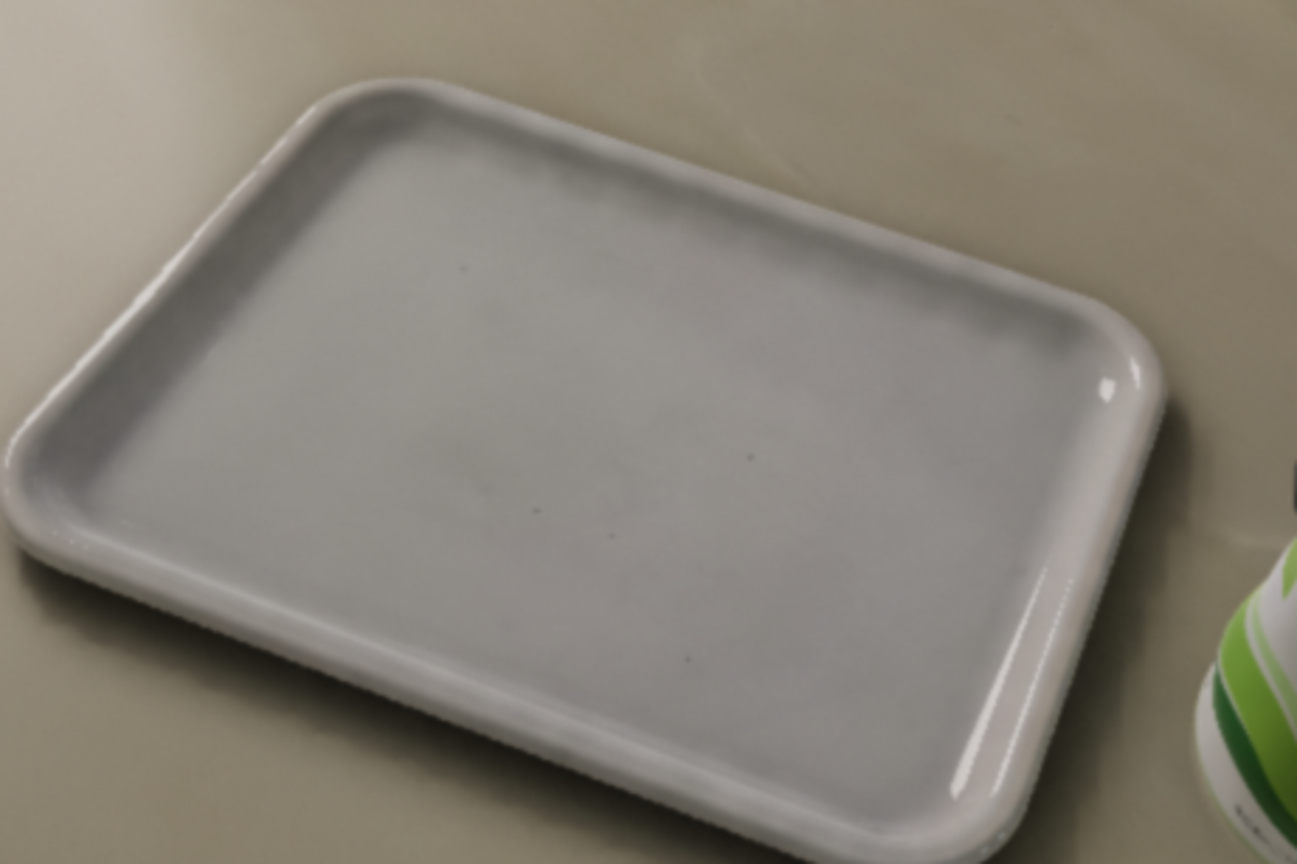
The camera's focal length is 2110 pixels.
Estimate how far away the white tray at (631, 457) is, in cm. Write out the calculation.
Real size ≈ 26.0 cm
Opposite edges: (138, 294), (1088, 629)
Apparent size = sqrt((1088 - 138)^2 + (629 - 294)^2) = 1007 px
Depth = focal length * real size / apparent size = 2110 * 26.0 / 1007 = 54.5 cm
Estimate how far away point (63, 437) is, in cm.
51.8
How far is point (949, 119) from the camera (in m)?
0.664
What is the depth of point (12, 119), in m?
0.611
